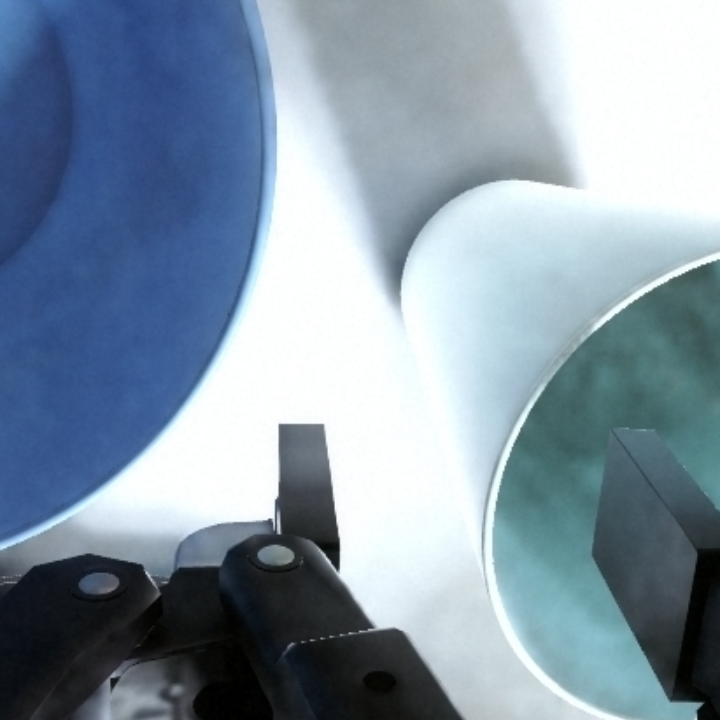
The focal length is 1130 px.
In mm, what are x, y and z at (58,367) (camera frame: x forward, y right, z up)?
(263, -71, -2)

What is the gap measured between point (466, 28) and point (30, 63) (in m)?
0.102

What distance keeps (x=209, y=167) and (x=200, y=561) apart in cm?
13.2

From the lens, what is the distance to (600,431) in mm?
279

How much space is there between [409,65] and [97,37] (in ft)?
0.242

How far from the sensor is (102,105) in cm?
26.0

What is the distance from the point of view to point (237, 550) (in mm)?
121

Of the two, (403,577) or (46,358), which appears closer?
(46,358)

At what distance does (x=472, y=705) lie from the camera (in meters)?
0.347

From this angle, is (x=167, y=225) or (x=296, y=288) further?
(x=296, y=288)

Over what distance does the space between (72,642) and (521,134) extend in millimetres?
213

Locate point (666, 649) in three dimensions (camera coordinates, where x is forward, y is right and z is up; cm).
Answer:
(14.2, 3.8, -3.6)

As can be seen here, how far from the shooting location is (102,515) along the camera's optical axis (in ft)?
0.989

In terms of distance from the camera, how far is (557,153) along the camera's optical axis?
292 millimetres

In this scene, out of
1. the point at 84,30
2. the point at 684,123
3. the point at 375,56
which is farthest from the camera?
the point at 684,123

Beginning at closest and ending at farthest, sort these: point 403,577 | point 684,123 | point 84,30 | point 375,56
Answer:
point 84,30, point 375,56, point 684,123, point 403,577

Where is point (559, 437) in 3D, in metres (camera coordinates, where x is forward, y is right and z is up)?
(0.282, 0.049, -0.019)

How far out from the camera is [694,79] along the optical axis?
0.293 metres

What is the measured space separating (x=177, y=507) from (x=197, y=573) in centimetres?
18.1

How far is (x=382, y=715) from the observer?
0.089 metres

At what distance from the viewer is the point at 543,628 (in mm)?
204

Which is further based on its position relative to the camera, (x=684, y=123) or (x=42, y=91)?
(x=684, y=123)

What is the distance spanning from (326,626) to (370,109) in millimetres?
192
